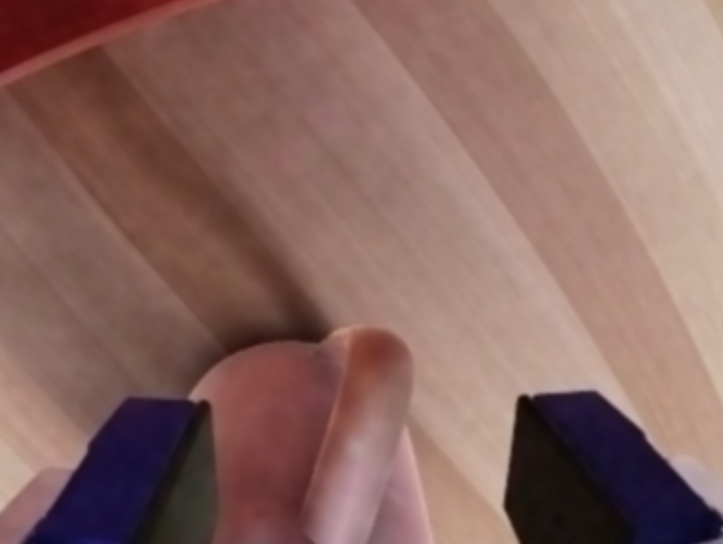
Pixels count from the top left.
I need to know which of the surface at [693, 365] and the surface at [164, 143] is farther from the camera.
The surface at [693, 365]
I need to know which of the surface at [564, 317] and the surface at [357, 49] is farther from the camera.
The surface at [564, 317]
What distance is the surface at [586, 64] from the camera at in m?
0.181 metres
Say the depth of the surface at [490, 293]. (Unit: m)
0.203 metres
What depth would a depth sensor at the camera report for the surface at [459, 156] in m?
0.188 metres
Work out how far the surface at [693, 365] is from the surface at [564, 317]. (Unit: m)
0.066 metres
